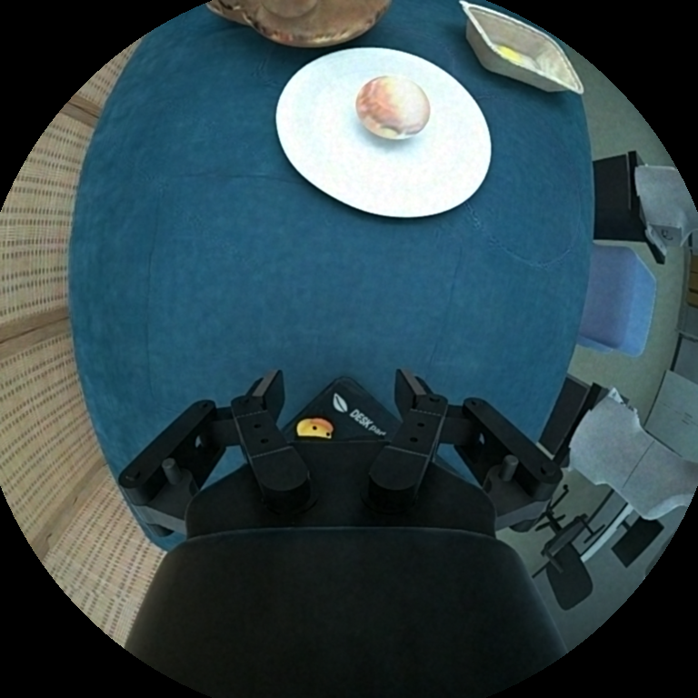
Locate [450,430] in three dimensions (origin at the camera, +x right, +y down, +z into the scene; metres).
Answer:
(0.044, 0.035, 0.102)

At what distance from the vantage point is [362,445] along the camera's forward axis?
79 mm

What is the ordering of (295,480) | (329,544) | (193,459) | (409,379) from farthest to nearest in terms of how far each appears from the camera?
(409,379)
(193,459)
(295,480)
(329,544)

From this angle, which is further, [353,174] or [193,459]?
[353,174]

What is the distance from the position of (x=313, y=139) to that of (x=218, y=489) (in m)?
0.26

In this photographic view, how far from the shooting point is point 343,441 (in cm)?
8.3

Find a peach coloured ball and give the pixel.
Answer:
(389, 108)

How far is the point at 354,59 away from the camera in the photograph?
0.456 feet

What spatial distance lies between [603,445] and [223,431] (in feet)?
1.68

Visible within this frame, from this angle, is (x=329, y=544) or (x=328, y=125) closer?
(x=329, y=544)

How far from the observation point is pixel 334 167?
0.615 feet

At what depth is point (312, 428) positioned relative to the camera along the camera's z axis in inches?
9.32

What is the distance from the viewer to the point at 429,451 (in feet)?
0.22

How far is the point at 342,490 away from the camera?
6.0cm

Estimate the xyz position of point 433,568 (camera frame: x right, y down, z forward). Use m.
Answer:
(0.009, 0.023, 0.019)

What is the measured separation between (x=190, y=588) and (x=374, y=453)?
0.07m

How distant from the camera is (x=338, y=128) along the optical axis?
0.18 metres
